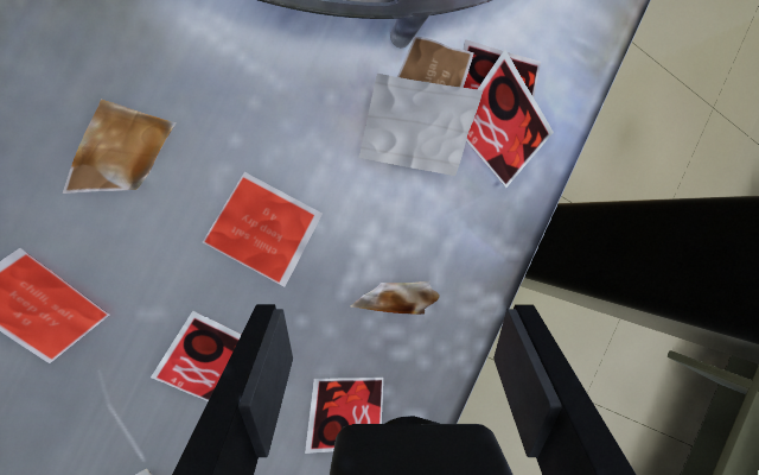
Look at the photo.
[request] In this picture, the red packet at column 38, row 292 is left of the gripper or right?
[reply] Hmm, left.
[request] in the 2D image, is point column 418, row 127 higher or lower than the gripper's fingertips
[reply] Point column 418, row 127 is higher in the 2D image.
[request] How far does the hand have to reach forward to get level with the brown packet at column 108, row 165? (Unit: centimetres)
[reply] The brown packet at column 108, row 165: 9 cm.
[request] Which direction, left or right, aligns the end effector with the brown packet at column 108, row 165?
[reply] I'd say left.
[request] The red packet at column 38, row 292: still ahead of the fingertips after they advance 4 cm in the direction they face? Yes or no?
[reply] Yes.
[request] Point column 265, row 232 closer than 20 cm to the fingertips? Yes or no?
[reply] Yes.
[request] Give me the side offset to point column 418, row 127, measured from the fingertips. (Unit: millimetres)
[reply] Approximately 19 mm right.
